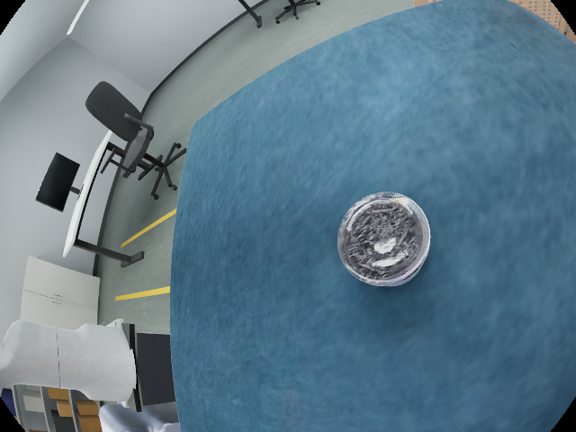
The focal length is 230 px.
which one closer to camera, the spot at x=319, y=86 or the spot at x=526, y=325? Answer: spot at x=526, y=325
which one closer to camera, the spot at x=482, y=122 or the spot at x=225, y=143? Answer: spot at x=482, y=122
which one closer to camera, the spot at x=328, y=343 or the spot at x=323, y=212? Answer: spot at x=328, y=343
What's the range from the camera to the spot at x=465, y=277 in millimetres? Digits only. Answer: 127
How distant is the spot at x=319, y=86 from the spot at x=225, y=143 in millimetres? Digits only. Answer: 162
